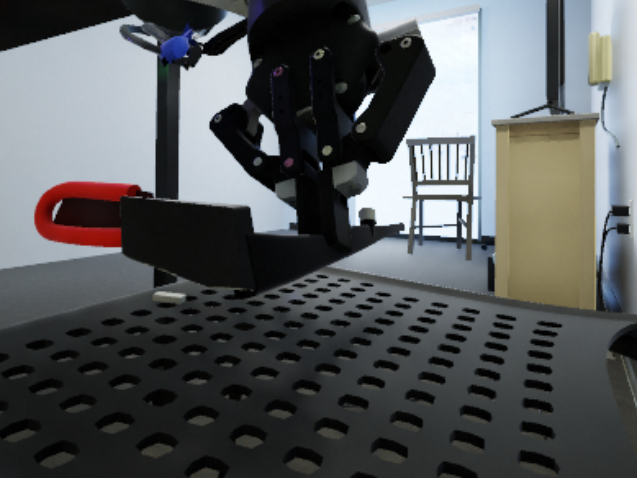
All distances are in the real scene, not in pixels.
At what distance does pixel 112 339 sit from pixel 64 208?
91mm

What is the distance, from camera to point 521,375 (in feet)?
0.776

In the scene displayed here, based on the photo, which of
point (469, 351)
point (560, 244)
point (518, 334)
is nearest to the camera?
point (469, 351)

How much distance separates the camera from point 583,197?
1465 mm

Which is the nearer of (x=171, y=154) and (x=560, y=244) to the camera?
(x=171, y=154)

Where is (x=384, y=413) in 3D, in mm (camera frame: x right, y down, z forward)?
(25, 68, 189)

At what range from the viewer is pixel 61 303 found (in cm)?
182.6

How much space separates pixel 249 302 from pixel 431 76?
20.1 centimetres

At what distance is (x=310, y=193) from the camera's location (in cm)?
20.9

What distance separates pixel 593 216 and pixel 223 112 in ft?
5.004

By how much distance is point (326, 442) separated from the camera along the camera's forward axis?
0.166 metres

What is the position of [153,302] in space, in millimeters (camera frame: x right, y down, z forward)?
(-119, 43, 305)

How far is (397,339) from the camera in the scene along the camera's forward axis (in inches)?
10.72

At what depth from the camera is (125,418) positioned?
17.0 cm

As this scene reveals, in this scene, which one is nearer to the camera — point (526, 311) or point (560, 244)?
point (526, 311)

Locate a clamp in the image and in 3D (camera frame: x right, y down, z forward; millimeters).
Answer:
(210, 254), at (-34, 4, 134)

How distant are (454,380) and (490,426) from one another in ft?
0.124

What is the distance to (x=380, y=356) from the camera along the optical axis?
24.6 centimetres
